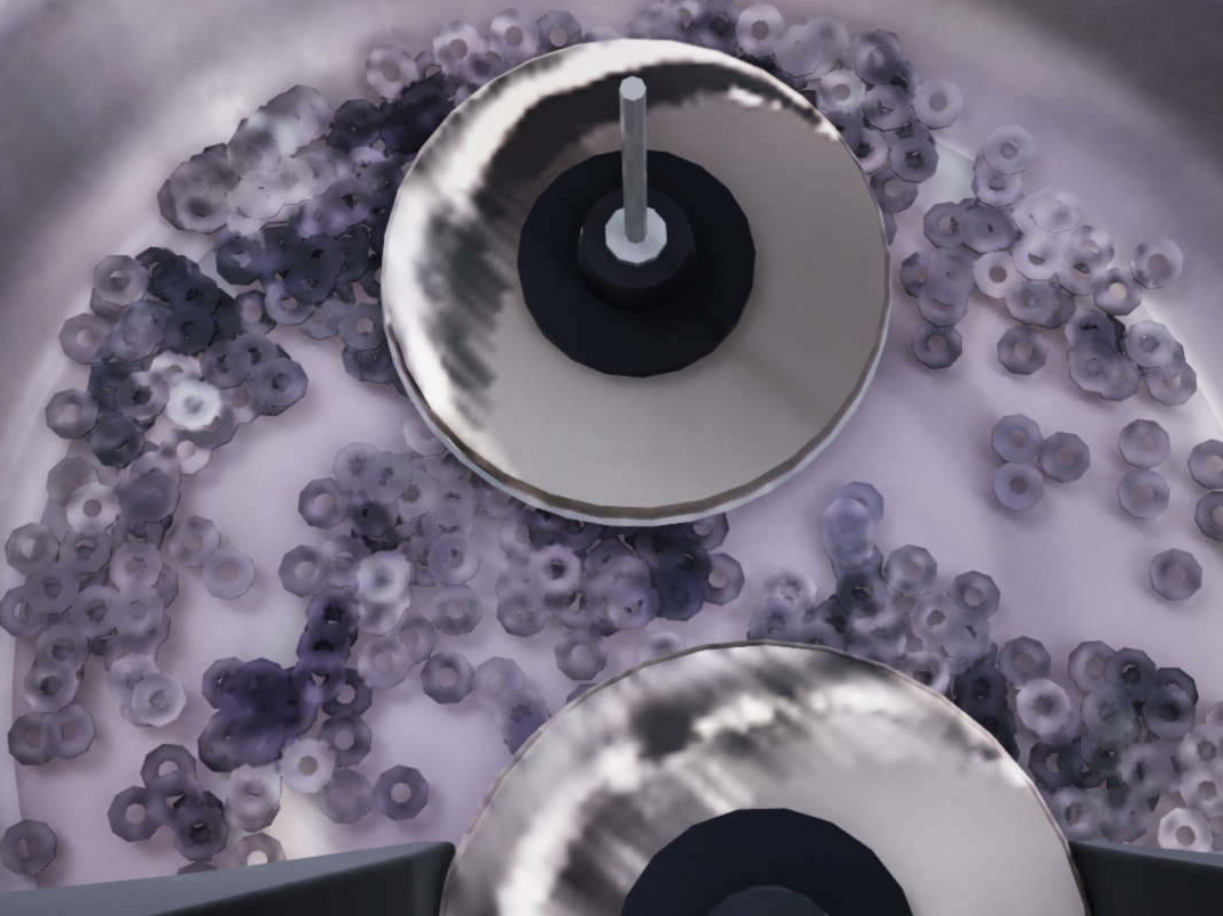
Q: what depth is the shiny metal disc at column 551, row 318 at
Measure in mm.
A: Roughly 118 mm from the viewpoint.
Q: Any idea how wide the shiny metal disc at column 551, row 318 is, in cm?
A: Looks like 3.9 cm.
